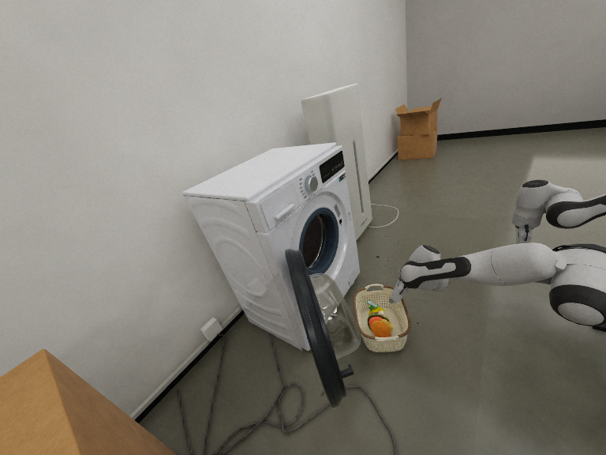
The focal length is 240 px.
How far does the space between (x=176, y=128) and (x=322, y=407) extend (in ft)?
4.357

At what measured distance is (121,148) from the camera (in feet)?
3.004

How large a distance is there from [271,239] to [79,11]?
97.0 centimetres

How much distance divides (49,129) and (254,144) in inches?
33.55

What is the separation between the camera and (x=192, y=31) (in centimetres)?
106.7

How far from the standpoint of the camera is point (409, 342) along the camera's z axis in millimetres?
1112

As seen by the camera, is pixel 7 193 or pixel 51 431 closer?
pixel 51 431

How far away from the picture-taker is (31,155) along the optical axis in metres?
0.742

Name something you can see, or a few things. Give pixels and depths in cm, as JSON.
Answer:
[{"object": "colourful plush toy", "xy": [386, 329], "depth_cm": 109.7}, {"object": "detergent drawer", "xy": [276, 204], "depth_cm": 82.8}, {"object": "open washing machine door", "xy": [318, 313], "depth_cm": 57.5}]

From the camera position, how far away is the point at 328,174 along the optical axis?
107.2 cm

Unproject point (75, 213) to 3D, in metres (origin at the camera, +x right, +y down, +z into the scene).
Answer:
(-0.793, -0.048, 0.837)

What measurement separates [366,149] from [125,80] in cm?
223.0

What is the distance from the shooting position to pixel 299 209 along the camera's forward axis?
3.088ft

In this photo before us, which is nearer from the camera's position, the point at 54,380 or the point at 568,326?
the point at 54,380

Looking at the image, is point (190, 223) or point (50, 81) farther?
point (190, 223)

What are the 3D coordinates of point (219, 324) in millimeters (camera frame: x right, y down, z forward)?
(-479, 556, 1381)

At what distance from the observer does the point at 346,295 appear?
1.438 meters

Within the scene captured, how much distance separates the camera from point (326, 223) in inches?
49.43
